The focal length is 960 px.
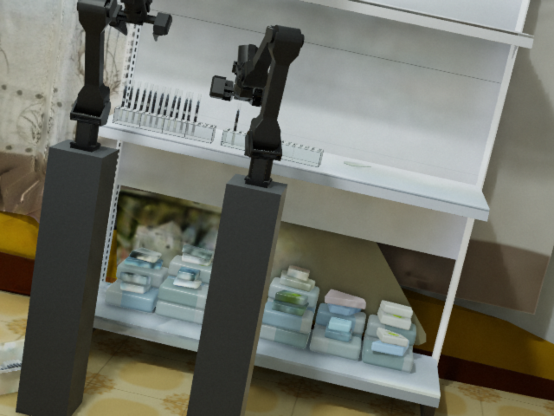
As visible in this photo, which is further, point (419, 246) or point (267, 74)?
point (419, 246)

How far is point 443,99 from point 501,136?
24.0 centimetres

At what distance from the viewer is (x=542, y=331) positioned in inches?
131.27

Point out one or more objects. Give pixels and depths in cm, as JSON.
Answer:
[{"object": "rounded rectangular block", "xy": [296, 282], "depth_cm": 312.1}, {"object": "large tissue pack", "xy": [318, 341], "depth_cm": 303.8}, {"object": "empty clear display holder", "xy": [301, 154], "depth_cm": 283.5}]

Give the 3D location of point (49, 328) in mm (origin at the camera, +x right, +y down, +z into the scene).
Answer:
(-598, 316, 2532)

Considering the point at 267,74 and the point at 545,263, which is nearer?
the point at 267,74

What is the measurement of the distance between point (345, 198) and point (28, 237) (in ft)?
3.754

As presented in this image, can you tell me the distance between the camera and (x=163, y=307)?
3076 millimetres

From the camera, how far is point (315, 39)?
9.975 ft

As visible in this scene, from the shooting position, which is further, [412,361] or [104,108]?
[412,361]

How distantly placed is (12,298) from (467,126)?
5.513 ft

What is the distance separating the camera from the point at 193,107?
3.135 m

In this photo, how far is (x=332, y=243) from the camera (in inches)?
125.17

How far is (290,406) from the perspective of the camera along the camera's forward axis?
9.662 ft

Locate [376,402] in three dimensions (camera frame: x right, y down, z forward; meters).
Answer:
(0.322, 0.626, 3.086)

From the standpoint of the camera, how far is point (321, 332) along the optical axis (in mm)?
3087

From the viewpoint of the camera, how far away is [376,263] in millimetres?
3171

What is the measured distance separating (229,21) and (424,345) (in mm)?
1308
